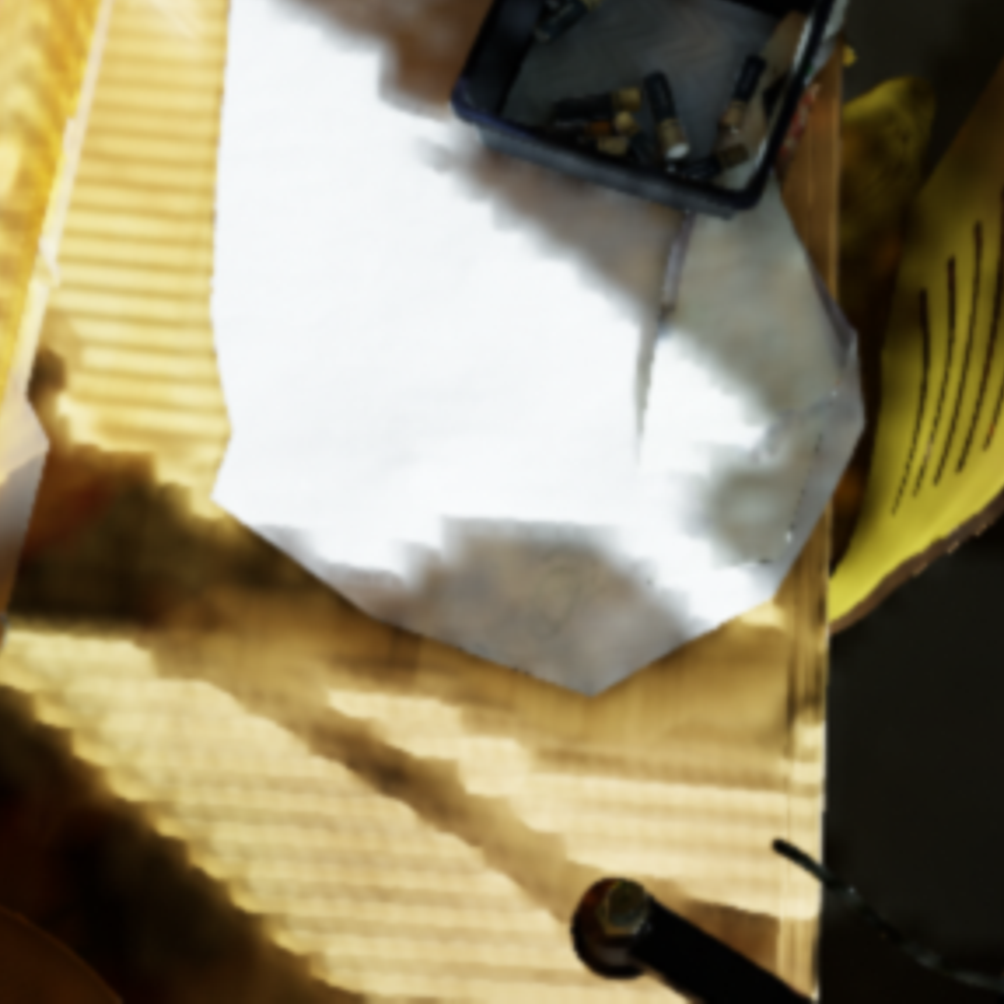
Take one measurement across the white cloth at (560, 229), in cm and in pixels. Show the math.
True size: about 31.2 cm
Endpoints: (217, 213), (804, 241)
Size in pixels = sqrt((804 - 217)^2 + (241 - 213)^2) = 588 px
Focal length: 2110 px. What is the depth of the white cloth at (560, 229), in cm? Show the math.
Distance = focal length * true size / size in pixels = 2110 * 31.2 / 588 = 112.0 cm
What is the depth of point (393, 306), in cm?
109.9
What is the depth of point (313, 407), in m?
1.067
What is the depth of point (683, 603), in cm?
103.2
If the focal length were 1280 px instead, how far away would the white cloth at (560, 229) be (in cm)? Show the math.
Distance = focal length * true size / size in pixels = 1280 * 31.2 / 588 = 67.9 cm
